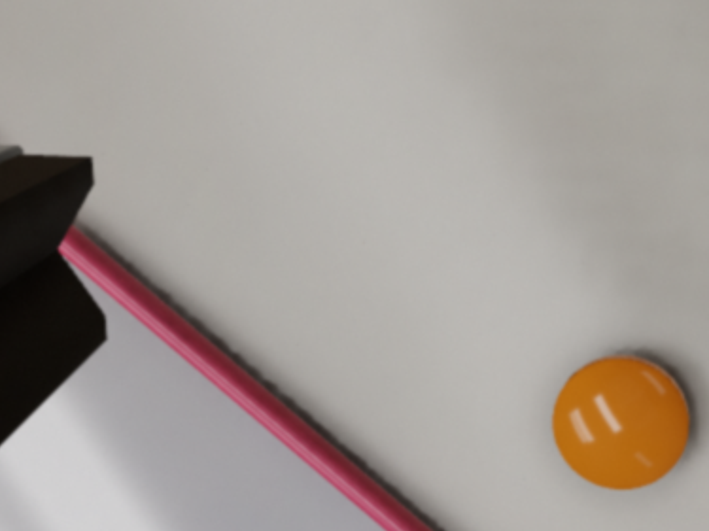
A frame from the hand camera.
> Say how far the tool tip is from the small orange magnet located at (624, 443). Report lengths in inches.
4.8
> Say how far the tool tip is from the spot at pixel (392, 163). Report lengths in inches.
5.0
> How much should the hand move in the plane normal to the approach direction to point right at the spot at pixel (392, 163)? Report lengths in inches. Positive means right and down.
(-0.8, 0.5)
